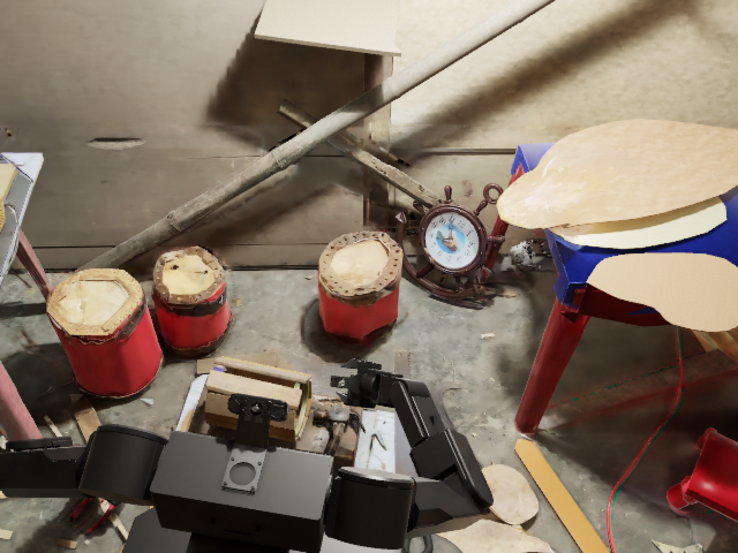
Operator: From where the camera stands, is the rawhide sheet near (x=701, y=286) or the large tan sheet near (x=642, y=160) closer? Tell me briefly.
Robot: That would be the rawhide sheet.
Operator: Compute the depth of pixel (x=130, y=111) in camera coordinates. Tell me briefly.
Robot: Depth: 2.28 metres.
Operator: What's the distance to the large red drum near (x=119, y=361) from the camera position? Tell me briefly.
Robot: It's about 2.10 metres away.
